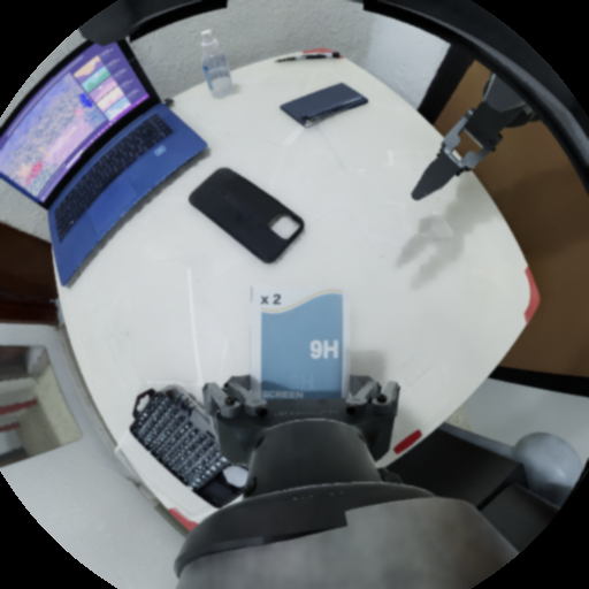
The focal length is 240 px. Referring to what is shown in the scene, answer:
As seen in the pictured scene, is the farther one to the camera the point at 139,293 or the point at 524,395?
the point at 524,395

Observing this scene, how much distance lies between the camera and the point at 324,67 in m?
0.347

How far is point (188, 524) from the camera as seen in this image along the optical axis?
22.9cm

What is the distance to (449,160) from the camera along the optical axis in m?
0.144

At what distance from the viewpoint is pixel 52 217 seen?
283mm

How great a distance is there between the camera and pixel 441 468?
24.8cm

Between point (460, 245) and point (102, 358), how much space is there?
0.568 m

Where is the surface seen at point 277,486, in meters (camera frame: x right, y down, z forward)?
(-0.004, 0.048, 0.046)

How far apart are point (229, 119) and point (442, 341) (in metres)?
0.483

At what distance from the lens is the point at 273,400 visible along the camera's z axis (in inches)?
5.01

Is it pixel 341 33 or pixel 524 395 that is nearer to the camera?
pixel 341 33

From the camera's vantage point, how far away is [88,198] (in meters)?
0.283

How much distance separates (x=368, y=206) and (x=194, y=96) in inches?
16.31

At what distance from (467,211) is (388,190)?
15.3 centimetres

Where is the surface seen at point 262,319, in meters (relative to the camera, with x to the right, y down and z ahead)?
(-0.028, 0.022, 0.204)

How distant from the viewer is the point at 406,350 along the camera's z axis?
275 mm

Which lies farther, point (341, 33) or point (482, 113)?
point (341, 33)
